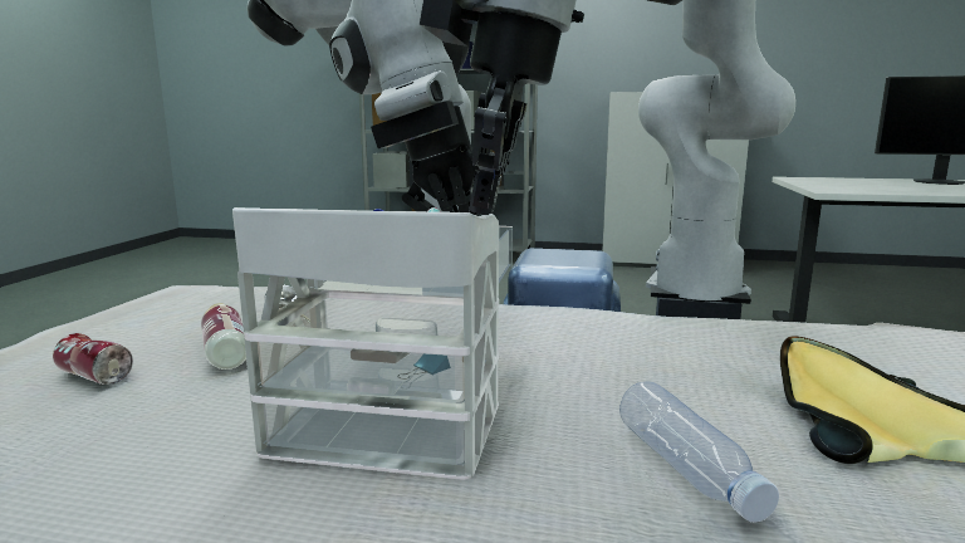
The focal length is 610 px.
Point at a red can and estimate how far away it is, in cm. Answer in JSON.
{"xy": [94, 357], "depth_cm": 73.1}
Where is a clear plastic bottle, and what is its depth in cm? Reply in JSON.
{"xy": [652, 411], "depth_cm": 58.4}
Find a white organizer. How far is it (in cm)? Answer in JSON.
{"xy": [425, 383], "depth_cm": 54.4}
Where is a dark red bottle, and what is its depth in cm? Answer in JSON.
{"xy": [223, 337], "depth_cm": 77.6}
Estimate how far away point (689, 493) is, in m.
0.534
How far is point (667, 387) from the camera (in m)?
0.738
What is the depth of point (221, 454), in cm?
60.2
